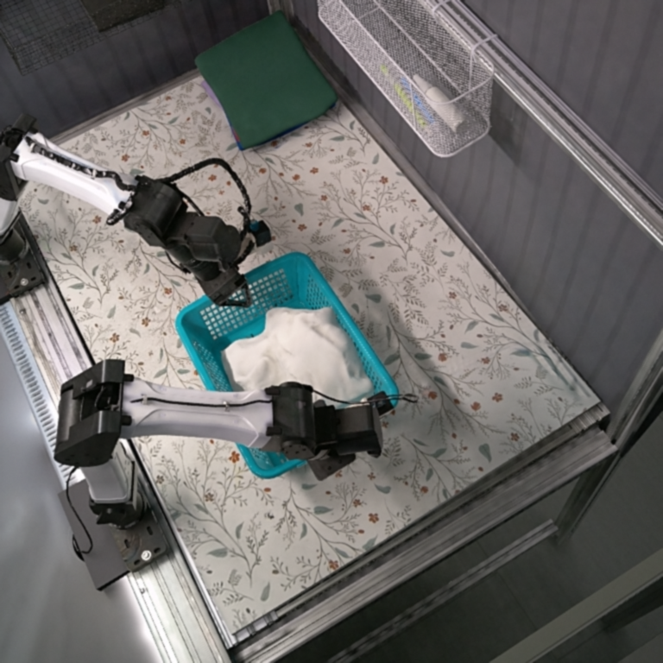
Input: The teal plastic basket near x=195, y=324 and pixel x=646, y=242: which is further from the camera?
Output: The teal plastic basket near x=195, y=324.
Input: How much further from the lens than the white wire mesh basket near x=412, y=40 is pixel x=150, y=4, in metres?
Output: Roughly 0.25 m.
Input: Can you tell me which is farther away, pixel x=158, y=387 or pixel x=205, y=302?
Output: Pixel x=205, y=302.
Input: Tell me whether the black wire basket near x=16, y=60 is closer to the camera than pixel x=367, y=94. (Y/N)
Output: Y.
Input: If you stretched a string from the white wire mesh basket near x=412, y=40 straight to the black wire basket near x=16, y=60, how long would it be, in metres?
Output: Roughly 0.72 m.
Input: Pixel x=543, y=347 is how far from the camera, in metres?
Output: Roughly 1.32 m.
